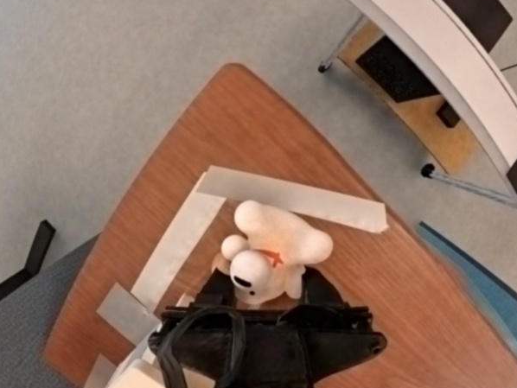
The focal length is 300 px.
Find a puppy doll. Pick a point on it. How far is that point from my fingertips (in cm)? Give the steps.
Where the fingertips would meet: pixel (267, 281), depth ~ 17.3 cm
Puppy doll: pixel (262, 259), depth ~ 14.3 cm
Ahead = object depth - fingertip depth = 14.3 - 17.3 = -3.0 cm
Right of the fingertips ~ -0.2 cm
Down from the fingertips ~ -1.9 cm
Distance = sqrt(ahead**2 + right**2 + down**2) = sqrt((-3.0)**2 + (-0.2)**2 + (-1.9)**2) = 3.6 cm
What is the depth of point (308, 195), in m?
0.208
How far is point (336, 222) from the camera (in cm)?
21.3
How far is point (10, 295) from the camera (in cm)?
28.4
